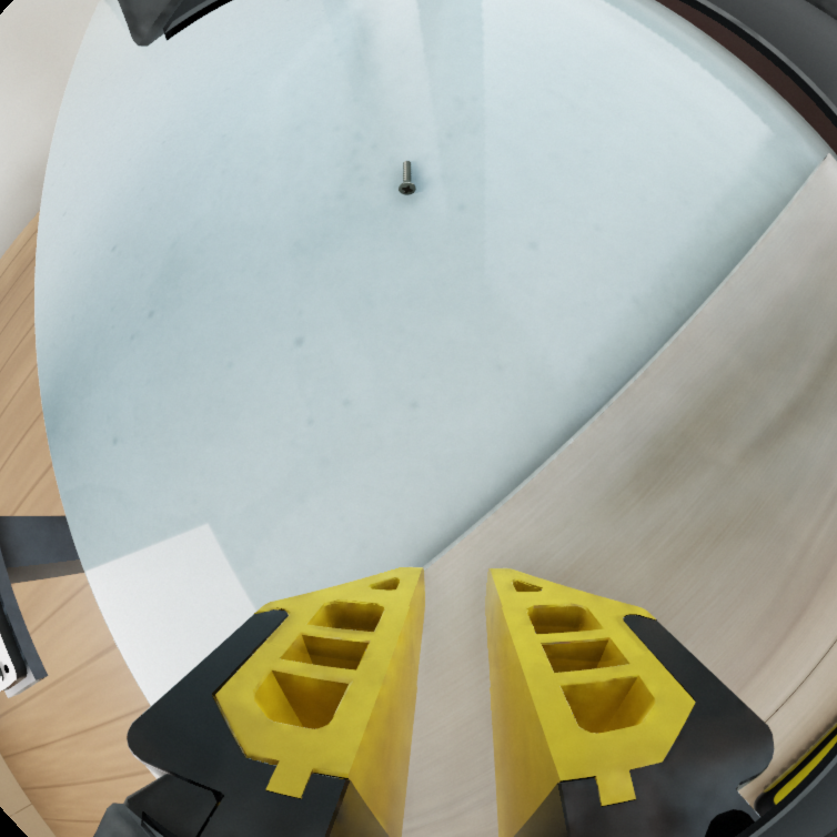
With the gripper as reference, pixel (540, 41) sits to the right.
The straight-line distance between the gripper tips and pixel (367, 164) is 7.2 in.
Getting the TCP in line with pixel (459, 283) takes 0.0 in to the right and 2.3 in up.
Pixel (459, 283) has a depth from the camera of 6.2 in.
Seen from the wrist camera, pixel (540, 41) sits off the gripper axis vertically, at 8.8 in up.
